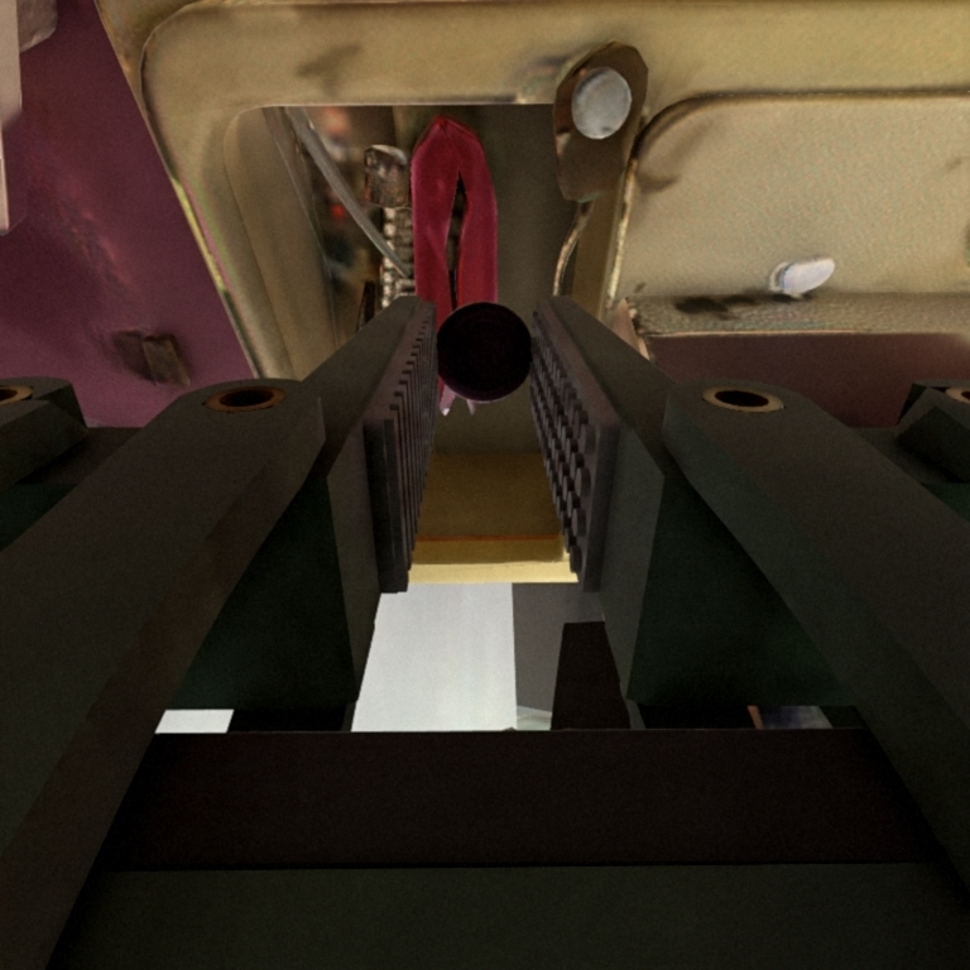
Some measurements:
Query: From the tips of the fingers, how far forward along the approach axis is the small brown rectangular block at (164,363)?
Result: 0.147 metres
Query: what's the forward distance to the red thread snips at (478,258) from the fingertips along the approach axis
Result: 0.082 metres
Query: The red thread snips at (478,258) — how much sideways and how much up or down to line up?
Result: 0.001 metres left, 0.011 metres up
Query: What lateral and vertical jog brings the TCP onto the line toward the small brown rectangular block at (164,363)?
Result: 0.149 metres left, 0.042 metres down
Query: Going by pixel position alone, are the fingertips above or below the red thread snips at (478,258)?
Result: below
